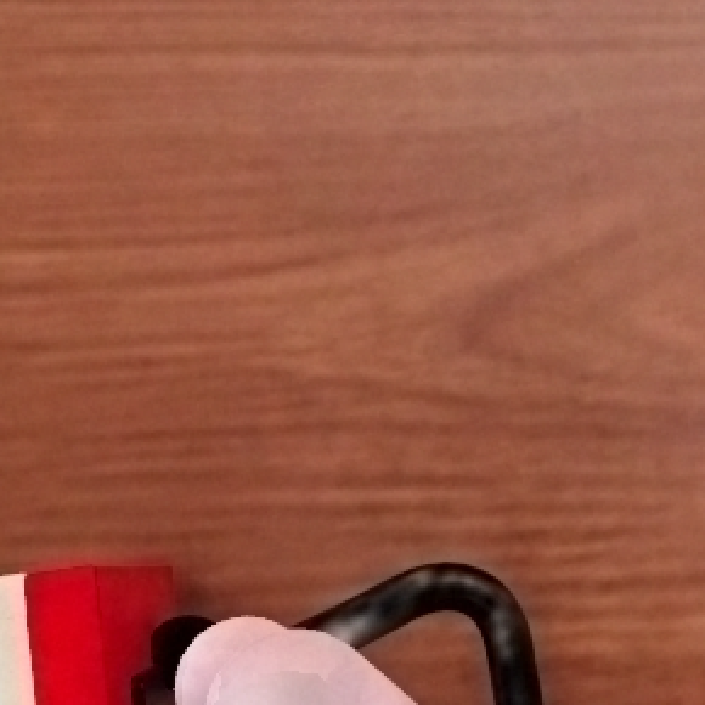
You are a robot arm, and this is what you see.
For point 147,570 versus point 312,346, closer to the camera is point 147,570.
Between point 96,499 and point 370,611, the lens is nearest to point 370,611.
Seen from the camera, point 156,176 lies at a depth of ten inches.
